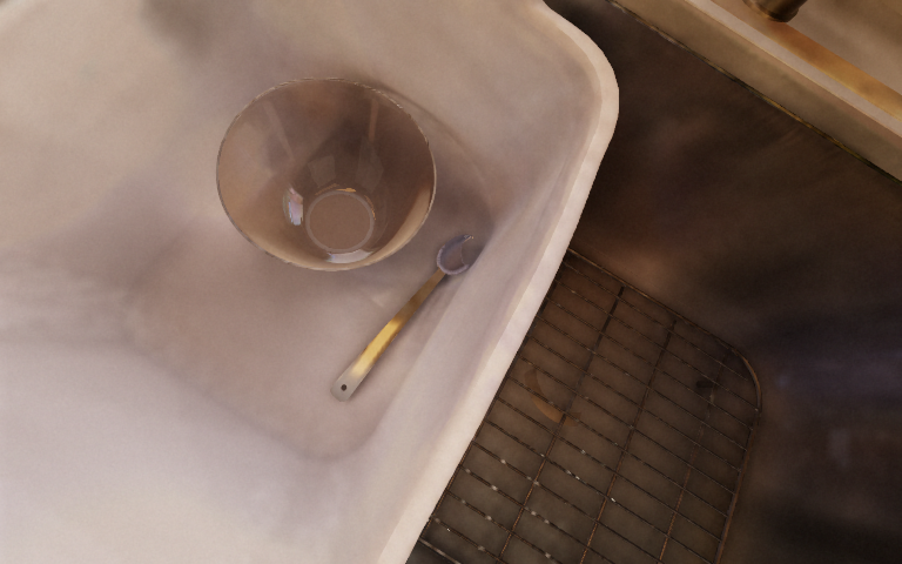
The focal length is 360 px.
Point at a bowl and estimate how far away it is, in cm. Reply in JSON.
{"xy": [275, 142], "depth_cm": 31.4}
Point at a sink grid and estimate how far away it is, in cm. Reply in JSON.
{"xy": [756, 416], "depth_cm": 38.9}
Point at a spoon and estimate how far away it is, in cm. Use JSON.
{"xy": [364, 362], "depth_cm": 31.9}
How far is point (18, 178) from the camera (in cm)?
20.6
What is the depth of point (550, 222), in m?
0.196
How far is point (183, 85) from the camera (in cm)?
26.3
